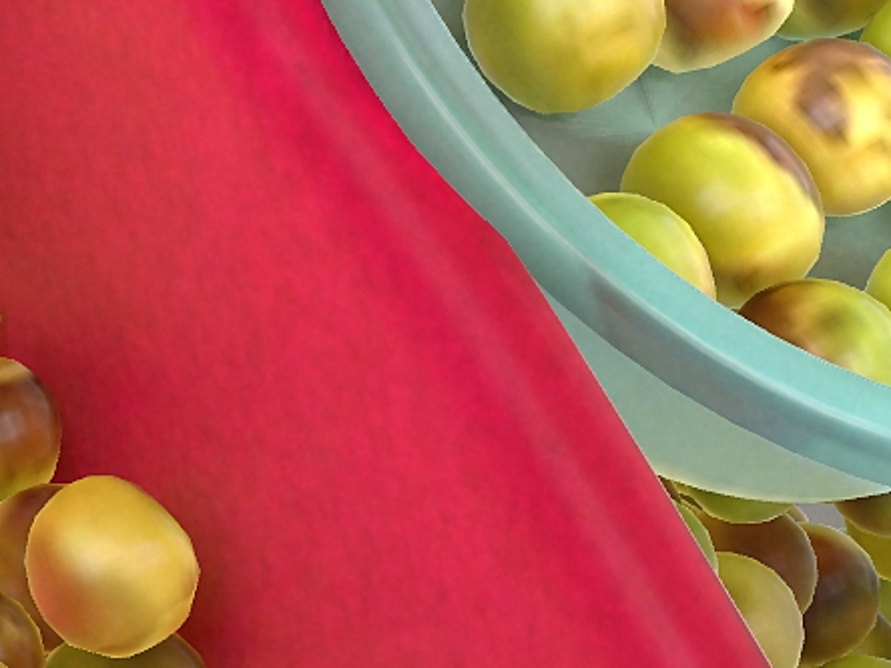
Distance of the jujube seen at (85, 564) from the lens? The depth is 100.3cm.
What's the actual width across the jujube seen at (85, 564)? Maybe 3.6cm.
